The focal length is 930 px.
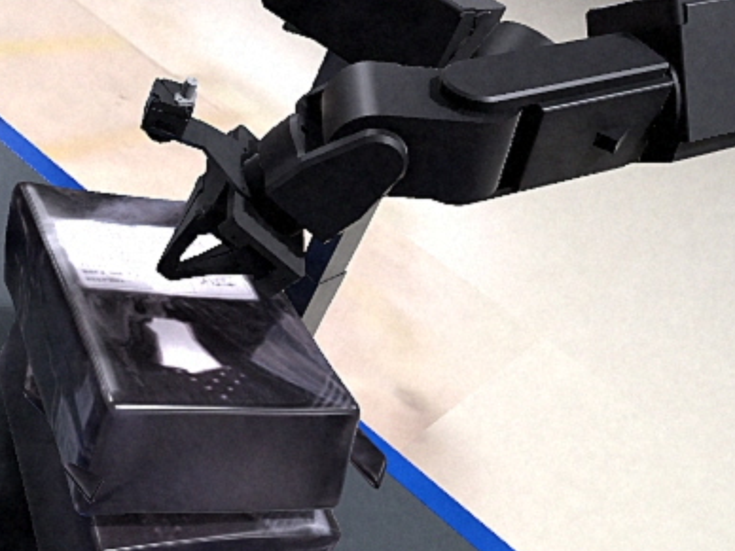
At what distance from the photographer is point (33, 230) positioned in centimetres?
76.2

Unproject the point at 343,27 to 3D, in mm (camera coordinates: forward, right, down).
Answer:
(1048, -28, -275)

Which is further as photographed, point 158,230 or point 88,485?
point 158,230

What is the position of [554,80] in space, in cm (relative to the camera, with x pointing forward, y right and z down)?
(55.9, 10.7, -11.3)

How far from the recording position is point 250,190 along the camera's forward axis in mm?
572

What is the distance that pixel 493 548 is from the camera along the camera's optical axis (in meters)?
1.035

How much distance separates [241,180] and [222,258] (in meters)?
0.075

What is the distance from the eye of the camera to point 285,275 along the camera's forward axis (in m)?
0.576

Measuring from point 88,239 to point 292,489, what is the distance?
0.269 m

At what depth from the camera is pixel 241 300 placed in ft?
2.578

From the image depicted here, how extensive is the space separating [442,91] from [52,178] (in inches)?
33.37

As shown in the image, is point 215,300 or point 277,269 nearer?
point 277,269

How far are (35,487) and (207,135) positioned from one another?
1.313 feet

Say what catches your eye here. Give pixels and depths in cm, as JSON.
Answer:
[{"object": "black parcel", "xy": [241, 381], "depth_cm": 69.6}]

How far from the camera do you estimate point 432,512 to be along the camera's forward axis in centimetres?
104.1

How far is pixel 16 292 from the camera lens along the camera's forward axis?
818mm

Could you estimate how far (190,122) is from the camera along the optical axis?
56.3cm

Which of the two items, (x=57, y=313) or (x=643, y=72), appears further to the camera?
(x=57, y=313)
